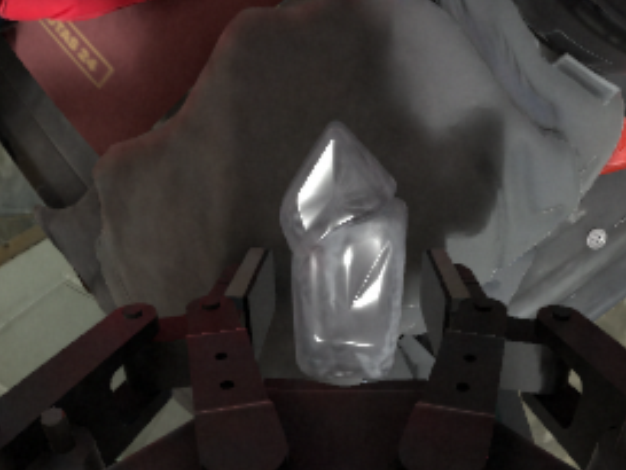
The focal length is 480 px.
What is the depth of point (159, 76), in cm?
19.9
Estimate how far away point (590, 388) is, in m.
0.085
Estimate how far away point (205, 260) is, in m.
0.158
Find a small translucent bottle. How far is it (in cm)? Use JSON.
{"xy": [363, 290], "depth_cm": 14.9}
